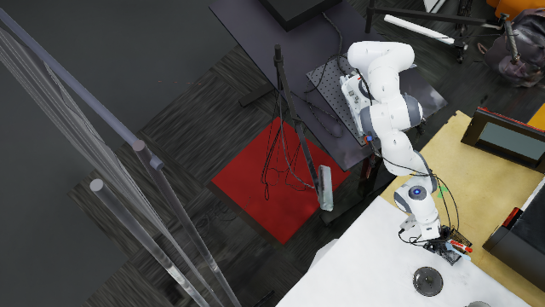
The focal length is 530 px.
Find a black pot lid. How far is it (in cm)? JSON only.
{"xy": [421, 278], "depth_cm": 218.1}
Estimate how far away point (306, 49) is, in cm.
261.5
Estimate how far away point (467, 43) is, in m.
3.604
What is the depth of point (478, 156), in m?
2.433
